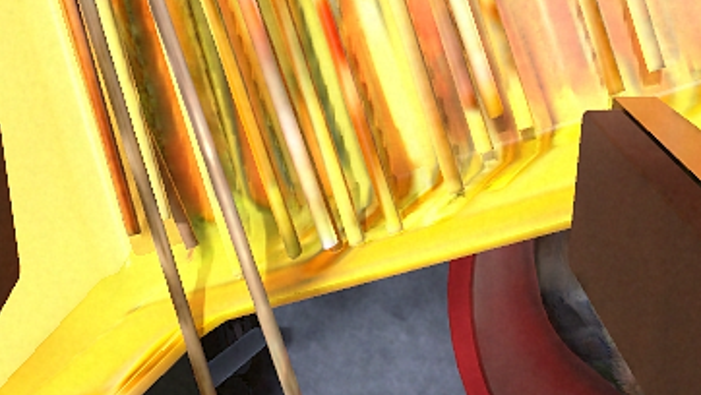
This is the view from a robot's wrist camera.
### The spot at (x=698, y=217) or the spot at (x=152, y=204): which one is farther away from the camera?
spot at (x=152, y=204)

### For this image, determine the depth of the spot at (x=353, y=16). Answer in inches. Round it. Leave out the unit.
8

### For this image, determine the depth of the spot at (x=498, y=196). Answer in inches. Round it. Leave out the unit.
7

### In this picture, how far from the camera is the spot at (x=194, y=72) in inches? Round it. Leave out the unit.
8

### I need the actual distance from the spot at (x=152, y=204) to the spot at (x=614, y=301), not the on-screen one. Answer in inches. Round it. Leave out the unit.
5

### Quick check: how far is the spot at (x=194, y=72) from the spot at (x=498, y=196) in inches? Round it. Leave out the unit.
3

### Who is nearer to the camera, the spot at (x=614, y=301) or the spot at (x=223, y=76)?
spot at (x=614, y=301)

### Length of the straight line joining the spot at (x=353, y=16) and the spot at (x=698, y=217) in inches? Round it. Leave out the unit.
6

